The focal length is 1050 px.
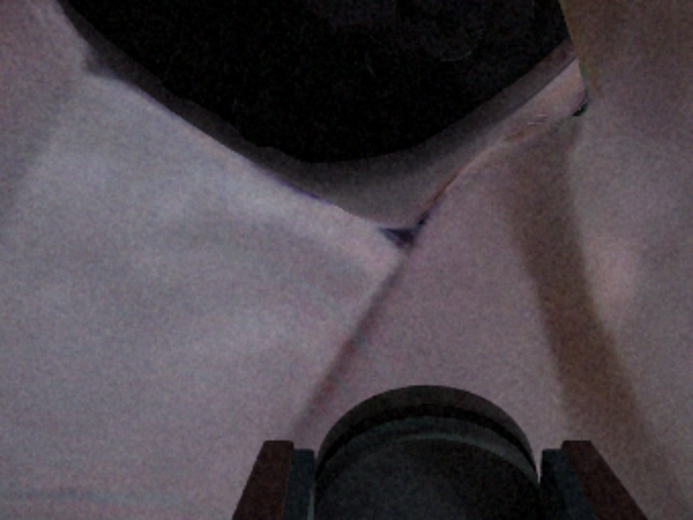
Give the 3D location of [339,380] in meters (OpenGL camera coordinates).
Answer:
(-0.002, -0.033, -0.291)

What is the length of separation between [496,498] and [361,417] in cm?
2.2

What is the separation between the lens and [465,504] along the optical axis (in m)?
0.14

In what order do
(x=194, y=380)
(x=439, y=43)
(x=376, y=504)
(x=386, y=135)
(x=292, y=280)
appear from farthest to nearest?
(x=386, y=135) > (x=439, y=43) > (x=292, y=280) > (x=194, y=380) > (x=376, y=504)

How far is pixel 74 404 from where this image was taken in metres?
0.26

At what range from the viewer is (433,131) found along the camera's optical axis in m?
0.54

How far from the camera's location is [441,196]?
0.33 meters

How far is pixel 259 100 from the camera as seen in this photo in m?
0.53

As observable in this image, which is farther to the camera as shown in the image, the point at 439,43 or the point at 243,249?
the point at 439,43

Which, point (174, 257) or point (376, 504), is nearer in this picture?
point (376, 504)

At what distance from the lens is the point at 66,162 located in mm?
281

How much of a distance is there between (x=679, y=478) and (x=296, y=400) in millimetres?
102

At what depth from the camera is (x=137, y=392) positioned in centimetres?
26.8

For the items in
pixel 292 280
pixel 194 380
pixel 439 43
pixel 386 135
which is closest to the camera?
pixel 194 380

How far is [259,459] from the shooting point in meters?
0.14

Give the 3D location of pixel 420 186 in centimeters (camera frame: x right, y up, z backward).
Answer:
(2.8, 2.7, -39.2)

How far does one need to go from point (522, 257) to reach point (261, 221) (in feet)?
0.25

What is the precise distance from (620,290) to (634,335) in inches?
0.55

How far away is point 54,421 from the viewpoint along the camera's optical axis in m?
0.25

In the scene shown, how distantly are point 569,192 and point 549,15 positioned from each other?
22.8cm

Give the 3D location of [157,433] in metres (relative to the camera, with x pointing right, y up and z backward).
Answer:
(-0.048, -0.044, -0.268)

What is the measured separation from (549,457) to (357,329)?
156 millimetres
